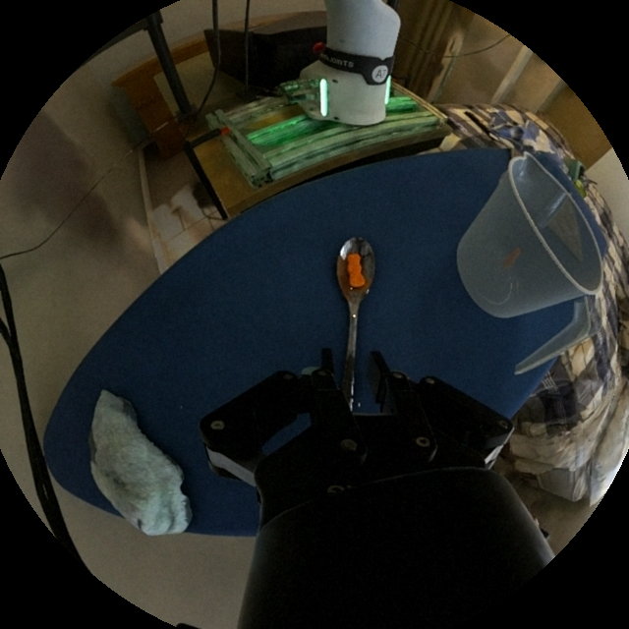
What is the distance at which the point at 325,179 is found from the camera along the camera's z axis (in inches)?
9.33

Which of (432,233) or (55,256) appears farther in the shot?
(55,256)

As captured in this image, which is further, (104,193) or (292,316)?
(104,193)

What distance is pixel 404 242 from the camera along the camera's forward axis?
0.708ft

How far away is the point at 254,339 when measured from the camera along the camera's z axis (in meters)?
0.19

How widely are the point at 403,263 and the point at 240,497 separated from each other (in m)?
0.26

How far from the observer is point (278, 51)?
0.30 metres

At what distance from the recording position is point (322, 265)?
0.683ft

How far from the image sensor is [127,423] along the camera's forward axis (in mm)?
154

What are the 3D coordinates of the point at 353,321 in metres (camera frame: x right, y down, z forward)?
(0.031, 0.006, 0.187)

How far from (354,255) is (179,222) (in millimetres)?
1438

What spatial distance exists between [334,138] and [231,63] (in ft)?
1.71

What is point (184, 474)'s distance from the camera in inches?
6.30

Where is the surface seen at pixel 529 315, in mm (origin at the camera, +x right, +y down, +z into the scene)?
(258, 2, 200)

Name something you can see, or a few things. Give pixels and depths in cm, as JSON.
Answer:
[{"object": "silver spoon", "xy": [362, 249], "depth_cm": 20.1}, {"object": "translucent measuring cup", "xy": [554, 259], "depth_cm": 8.7}]

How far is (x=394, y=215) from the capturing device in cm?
22.4

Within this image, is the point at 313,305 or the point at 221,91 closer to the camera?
the point at 313,305

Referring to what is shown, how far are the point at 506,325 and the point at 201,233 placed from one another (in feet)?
4.62
